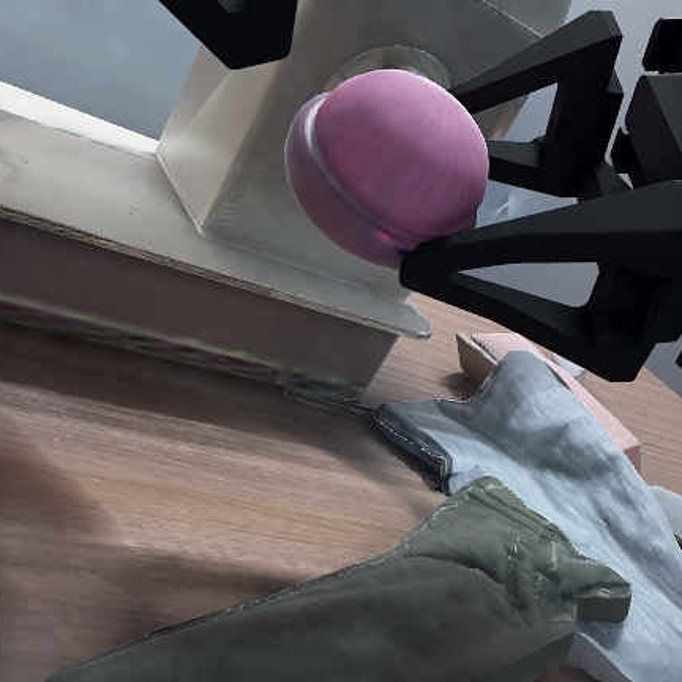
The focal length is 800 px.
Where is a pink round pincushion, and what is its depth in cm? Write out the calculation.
Position in the image: (384, 153)
Edges: (304, 213), (472, 118)
Span in the image = √((472 − 304)² + (213 − 118)²) = 193 px
Physical span ≈ 5.8 cm
Depth = focal length × physical span ÷ span in the image = 800 × 5.8 ÷ 193 = 24.0 cm
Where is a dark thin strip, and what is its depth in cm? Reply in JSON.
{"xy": [365, 414], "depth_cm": 43.3}
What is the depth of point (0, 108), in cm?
40.6
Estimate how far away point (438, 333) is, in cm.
62.9
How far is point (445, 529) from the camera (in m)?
0.336
